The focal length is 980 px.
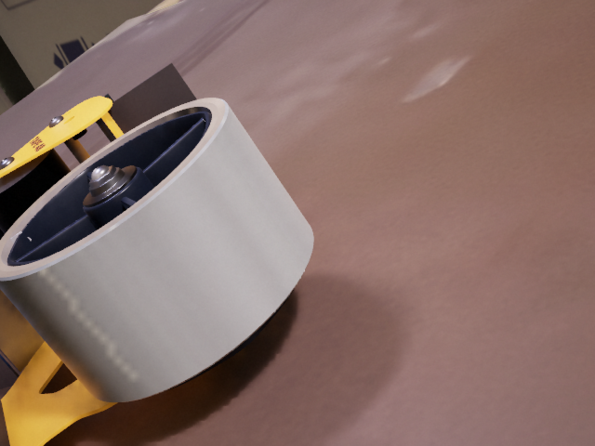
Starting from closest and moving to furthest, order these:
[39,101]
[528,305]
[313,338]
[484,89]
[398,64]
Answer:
1. [528,305]
2. [313,338]
3. [484,89]
4. [398,64]
5. [39,101]

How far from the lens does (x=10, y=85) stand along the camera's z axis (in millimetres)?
1526

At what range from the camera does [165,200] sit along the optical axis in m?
0.256

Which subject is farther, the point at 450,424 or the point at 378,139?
the point at 378,139

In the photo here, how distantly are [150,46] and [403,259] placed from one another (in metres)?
0.501

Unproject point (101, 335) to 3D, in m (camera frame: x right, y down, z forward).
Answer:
(-0.053, 0.031, 0.267)

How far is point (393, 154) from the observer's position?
389 mm

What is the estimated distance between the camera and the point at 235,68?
60.4 centimetres

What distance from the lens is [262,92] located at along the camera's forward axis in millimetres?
537

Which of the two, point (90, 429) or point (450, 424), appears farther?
point (90, 429)

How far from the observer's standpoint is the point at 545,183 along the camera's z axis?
316 millimetres

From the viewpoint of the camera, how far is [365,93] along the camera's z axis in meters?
0.461

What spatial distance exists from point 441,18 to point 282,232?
254mm

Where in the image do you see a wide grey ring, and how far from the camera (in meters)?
(210, 267), 0.264 meters

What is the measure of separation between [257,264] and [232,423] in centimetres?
5.0

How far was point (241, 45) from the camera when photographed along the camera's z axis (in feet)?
2.106

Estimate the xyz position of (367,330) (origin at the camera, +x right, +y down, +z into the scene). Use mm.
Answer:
(21, 32, 294)

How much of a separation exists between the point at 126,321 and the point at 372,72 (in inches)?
9.98
